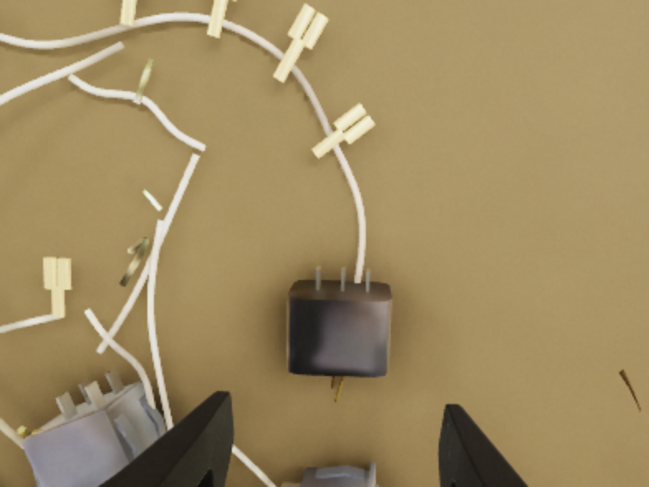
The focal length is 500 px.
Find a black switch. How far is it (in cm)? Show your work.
Location: (343, 337)
Edges: (286, 319), (390, 323)
Size in pixels = sqrt((390 - 286)**2 + (323 - 319)**2) = 104 px
Physical size ~ 2.8 cm
Depth = focal length * physical size / size in pixels = 500 * 2.8 / 104 = 13.5 cm
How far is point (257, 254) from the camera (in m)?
0.151
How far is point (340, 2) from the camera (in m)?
0.139
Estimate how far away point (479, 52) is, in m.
0.141
